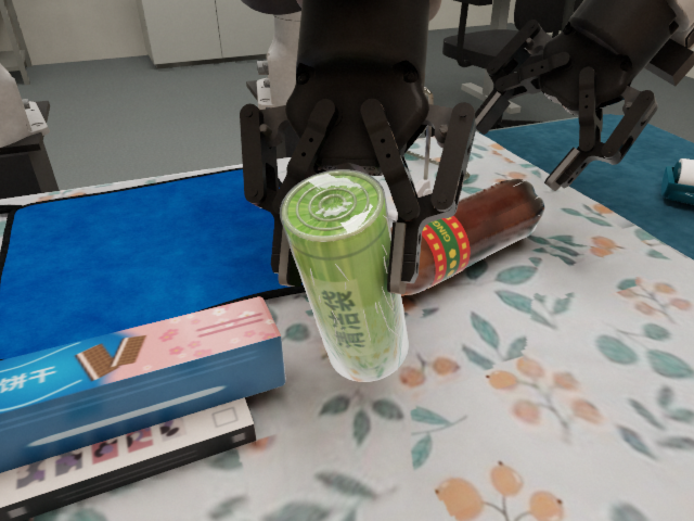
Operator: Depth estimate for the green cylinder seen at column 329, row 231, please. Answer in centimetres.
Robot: approximately 27.2 cm
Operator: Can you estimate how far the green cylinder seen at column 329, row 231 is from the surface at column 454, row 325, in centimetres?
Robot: approximately 23.7 cm
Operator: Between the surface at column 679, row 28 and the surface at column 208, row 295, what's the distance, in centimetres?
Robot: approximately 46.0 cm
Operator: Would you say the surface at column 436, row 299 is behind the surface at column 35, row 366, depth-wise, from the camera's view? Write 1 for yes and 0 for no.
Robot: 1
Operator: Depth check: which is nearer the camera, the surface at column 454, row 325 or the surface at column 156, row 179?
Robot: the surface at column 454, row 325
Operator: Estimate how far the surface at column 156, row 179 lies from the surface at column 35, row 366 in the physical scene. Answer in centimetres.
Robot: approximately 40.6 cm
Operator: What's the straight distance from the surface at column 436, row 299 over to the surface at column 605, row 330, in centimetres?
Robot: approximately 14.6 cm
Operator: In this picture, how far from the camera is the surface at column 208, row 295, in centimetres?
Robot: approximately 50.6 cm
